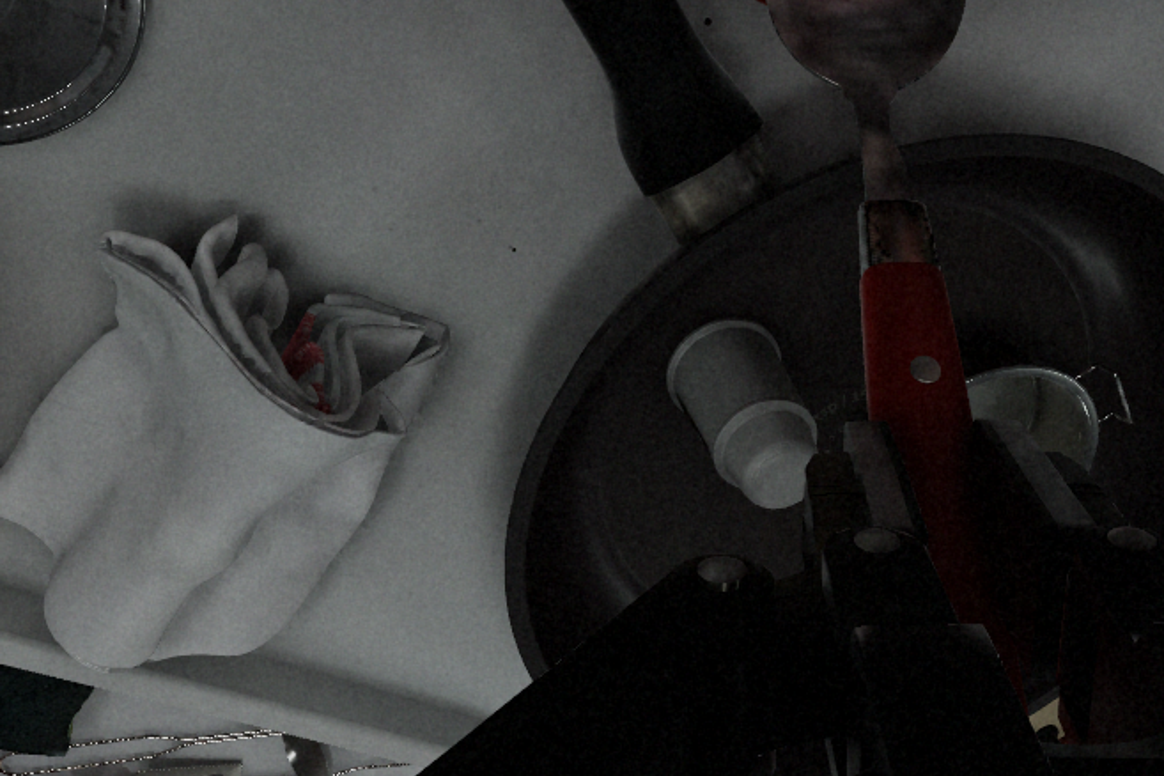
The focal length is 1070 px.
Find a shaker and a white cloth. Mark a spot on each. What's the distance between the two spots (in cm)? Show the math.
Shaker: at (702, 371), depth ≈ 39.3 cm
White cloth: at (206, 550), depth ≈ 31.7 cm
Gap across the image ≈ 15.6 cm
Depth gap = 39.3 − 31.7 = 7.6 cm
Distance = √(gap across the image² + depth gap²) = √(15.6² + 7.6²) = 17.4 cm
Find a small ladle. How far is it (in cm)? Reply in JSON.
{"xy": [312, 764], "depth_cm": 46.5}
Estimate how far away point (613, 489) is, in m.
0.438
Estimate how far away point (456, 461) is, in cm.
41.4
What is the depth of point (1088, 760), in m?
0.091
